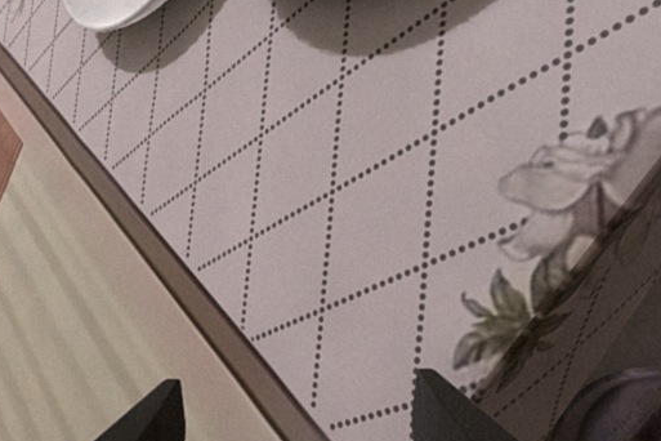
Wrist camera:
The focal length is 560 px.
> State the distance between the gripper fingertips and point <260, 387>. In inches, please.
8.5 in.
> How far should I advance the hand so its fingertips are level with point <70, 364>? In inches, please.
10.6 in.
> Is point <70, 364> to the gripper's left or to its right?
Left.
